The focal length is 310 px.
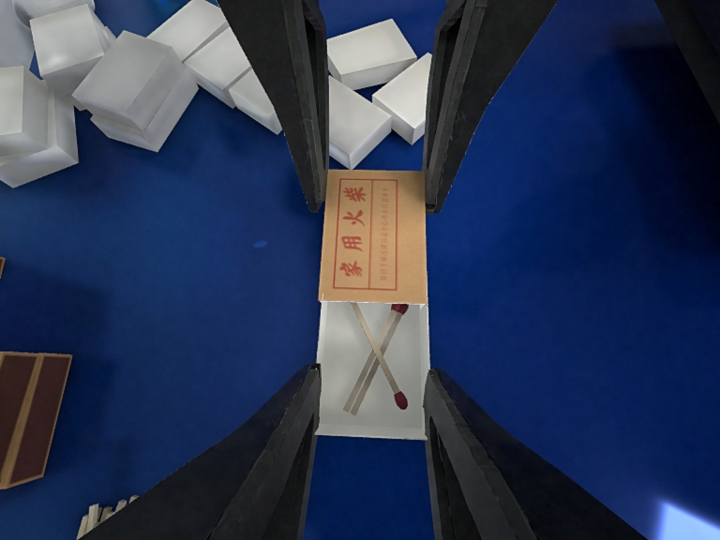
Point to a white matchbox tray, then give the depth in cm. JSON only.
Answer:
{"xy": [152, 76], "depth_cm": 16.6}

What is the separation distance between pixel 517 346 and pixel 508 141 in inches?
4.66

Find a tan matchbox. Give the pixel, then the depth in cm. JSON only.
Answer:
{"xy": [371, 209], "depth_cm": 11.1}

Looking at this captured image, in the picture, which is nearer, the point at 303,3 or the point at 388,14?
the point at 303,3

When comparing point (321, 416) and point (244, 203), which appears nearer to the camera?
point (321, 416)

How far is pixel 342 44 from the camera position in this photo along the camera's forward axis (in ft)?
0.62

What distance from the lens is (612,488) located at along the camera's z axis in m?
0.13

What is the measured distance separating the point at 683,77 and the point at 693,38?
0.03 metres

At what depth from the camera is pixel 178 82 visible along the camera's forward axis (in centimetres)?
18.2

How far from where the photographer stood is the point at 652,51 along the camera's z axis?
0.666ft

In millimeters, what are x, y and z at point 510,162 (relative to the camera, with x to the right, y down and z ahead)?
(86, -61, 177)

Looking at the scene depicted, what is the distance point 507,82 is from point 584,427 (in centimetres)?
19.8

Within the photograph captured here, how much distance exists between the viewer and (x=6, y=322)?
0.498 ft

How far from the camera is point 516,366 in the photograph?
142mm

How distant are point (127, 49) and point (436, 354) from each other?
233mm

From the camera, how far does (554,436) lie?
0.13 metres

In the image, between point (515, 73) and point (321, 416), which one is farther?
point (515, 73)

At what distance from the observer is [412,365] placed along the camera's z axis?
0.11m

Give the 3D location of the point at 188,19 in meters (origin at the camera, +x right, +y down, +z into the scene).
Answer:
(-0.110, -0.161, 0.199)
